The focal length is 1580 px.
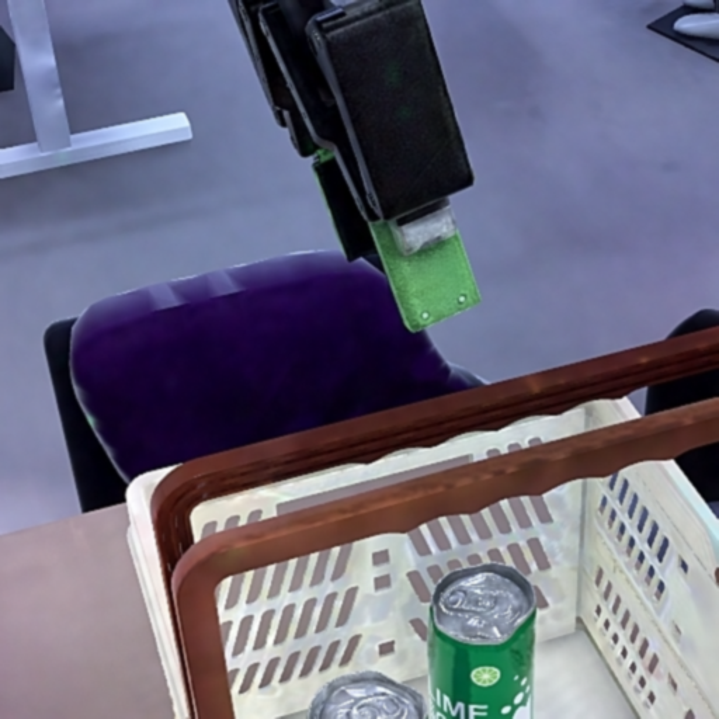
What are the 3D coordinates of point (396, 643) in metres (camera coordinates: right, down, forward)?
(0.020, 0.156, 0.868)

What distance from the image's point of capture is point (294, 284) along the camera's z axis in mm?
1481

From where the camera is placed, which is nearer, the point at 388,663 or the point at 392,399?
the point at 388,663

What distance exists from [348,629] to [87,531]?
0.784ft

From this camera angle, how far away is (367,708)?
2.324ft

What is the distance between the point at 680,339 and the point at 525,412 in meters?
0.065

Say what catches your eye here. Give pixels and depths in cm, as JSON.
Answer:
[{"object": "cream shopping basket", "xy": [252, 478], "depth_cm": 54.7}, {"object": "green drink can", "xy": [485, 680], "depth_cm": 74.9}]

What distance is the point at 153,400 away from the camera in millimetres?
1501

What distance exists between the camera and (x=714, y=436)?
549 millimetres

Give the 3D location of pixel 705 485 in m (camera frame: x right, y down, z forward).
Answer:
(0.491, 0.178, 2.244)

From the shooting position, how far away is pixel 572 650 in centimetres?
90.2

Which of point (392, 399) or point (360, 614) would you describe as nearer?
point (360, 614)

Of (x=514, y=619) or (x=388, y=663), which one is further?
(x=388, y=663)

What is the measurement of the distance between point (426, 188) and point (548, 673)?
526mm

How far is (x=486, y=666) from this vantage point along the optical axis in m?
0.743

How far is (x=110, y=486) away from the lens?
1640 millimetres

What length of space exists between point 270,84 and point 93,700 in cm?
51.7

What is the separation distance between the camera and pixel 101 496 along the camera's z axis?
5.393 ft
